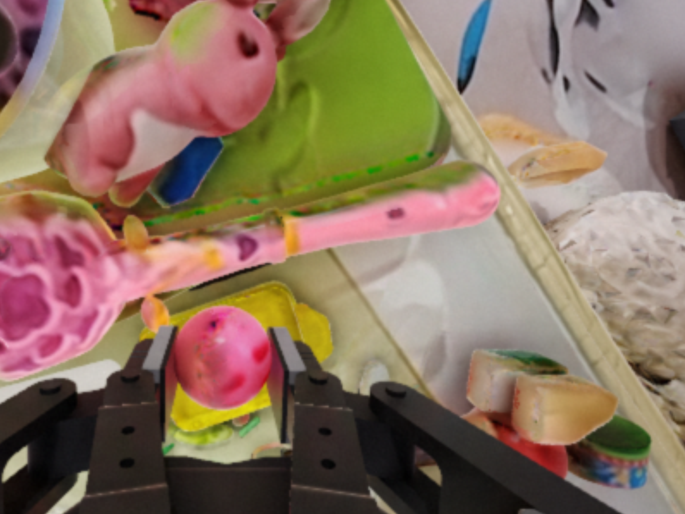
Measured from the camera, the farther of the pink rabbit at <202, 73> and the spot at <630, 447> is the spot at <630, 447>.
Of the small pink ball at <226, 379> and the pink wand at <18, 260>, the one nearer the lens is the small pink ball.
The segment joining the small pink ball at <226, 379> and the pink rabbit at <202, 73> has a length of 10.2 cm.
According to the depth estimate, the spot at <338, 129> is 21.3 cm from the camera.
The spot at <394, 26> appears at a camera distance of 21.1 cm.
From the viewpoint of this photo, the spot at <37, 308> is 15.5 cm away.
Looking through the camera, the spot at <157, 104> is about 13.5 cm away.
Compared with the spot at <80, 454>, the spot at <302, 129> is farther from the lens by 11.9 cm.
